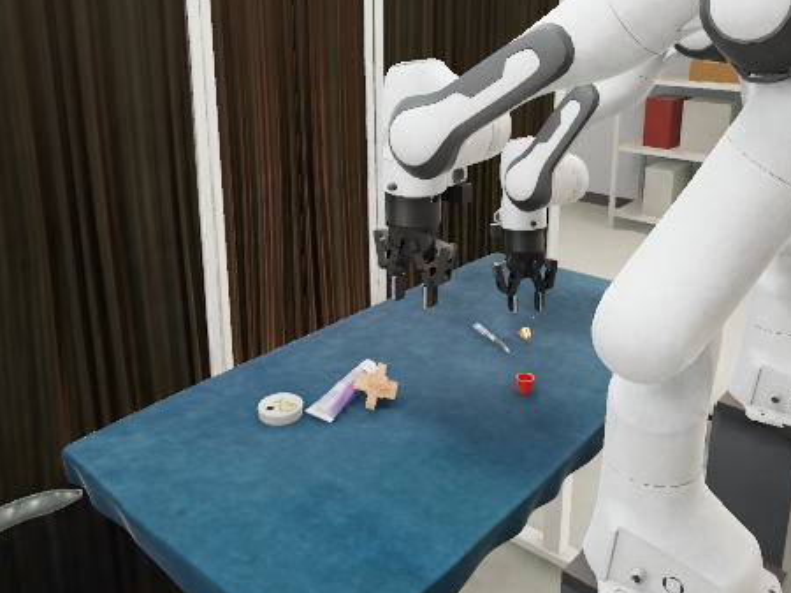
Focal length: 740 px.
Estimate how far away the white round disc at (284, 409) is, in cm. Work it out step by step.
Physical span ≈ 6.9 cm
Opposite edges: (258, 409), (301, 409)
Apparent span = 301 − 258 = 43 px
Depth = focal length × physical span ÷ apparent span = 740 × 6.9 ÷ 43 = 118.7 cm
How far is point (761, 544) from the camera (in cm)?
125.2
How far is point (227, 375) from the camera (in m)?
1.338
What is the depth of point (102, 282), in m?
1.313
